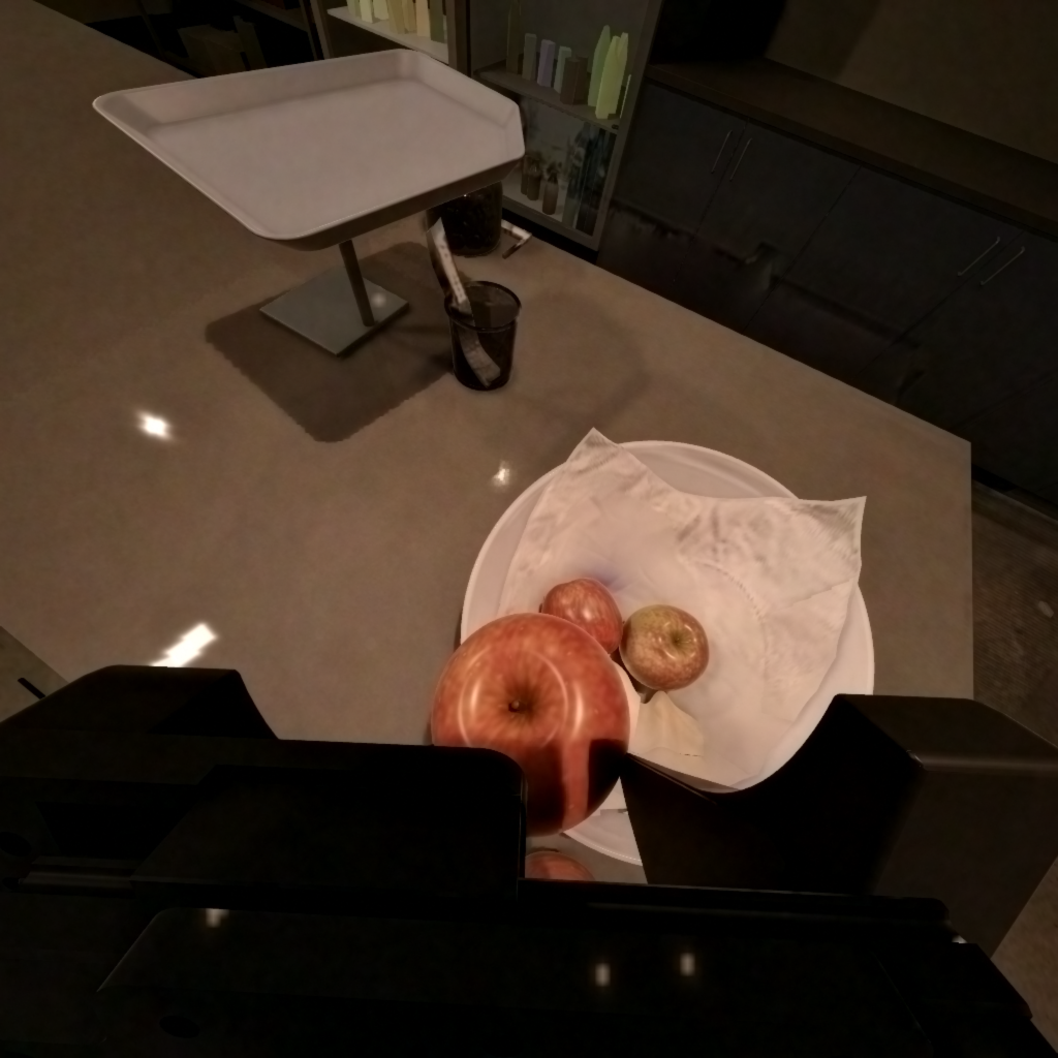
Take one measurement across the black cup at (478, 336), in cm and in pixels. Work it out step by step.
Actual span ~ 8.6 cm
Opposite edges: (450, 336), (515, 336)
Span in pixels = 515 - 450 = 65 px
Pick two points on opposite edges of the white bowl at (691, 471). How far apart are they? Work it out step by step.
Actual span ~ 13.8 cm
Opposite edges: (631, 454), (794, 495)
Span in pixels = sqrt((794 - 631)**2 + (495 - 454)**2) = 168 px
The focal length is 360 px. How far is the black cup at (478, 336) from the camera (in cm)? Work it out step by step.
Depth = focal length * actual span / span in pixels = 360 * 8.6 / 65 = 47.6 cm
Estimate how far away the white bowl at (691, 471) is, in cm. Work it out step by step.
Depth = focal length * actual span / span in pixels = 360 * 13.8 / 168 = 29.6 cm
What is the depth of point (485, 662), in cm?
13.9
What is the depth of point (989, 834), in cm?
4.0
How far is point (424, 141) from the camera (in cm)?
35.0
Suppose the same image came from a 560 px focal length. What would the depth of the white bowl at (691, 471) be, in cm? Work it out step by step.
Depth = focal length * actual span / span in pixels = 560 * 13.8 / 168 = 46.0 cm
